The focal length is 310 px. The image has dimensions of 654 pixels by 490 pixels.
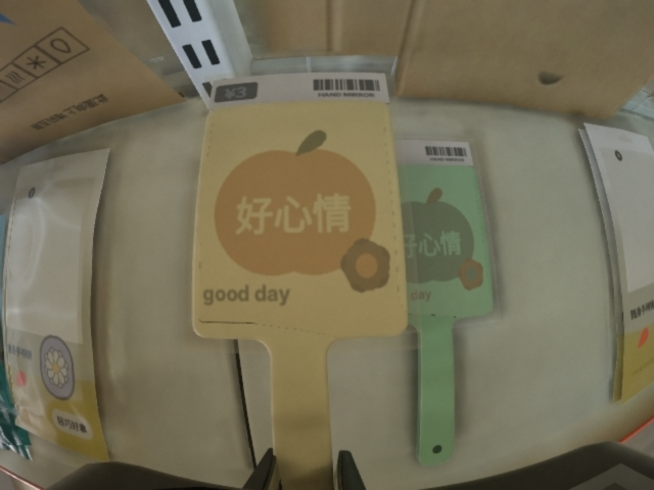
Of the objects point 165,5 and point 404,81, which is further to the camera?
point 404,81

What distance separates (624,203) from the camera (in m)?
0.170

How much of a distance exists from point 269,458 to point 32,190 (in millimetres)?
261

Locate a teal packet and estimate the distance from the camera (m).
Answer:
(4, 390), 0.140 m

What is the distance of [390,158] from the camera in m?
0.111

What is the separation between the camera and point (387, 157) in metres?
0.112

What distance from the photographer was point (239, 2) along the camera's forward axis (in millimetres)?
112

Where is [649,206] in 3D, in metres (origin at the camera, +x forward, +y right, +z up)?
(0.171, 0.286, 0.034)

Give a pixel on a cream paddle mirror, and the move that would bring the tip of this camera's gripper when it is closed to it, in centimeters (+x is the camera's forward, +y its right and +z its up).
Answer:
(258, 277), offset (0.6, -1.6, 7.0)

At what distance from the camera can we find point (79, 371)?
0.494 ft

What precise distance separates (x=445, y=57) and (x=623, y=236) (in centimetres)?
19.2

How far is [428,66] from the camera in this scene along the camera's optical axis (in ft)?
0.536

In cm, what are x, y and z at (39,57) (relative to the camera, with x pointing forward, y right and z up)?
(9.2, -14.9, 9.7)

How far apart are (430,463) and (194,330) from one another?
0.500 ft

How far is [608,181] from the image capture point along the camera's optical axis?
0.174 m

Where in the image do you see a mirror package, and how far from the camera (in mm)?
[61,267], 162 mm

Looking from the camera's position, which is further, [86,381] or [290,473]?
[86,381]

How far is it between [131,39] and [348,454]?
260 mm

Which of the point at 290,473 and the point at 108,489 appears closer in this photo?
the point at 108,489

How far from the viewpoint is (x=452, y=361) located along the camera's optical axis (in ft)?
0.513
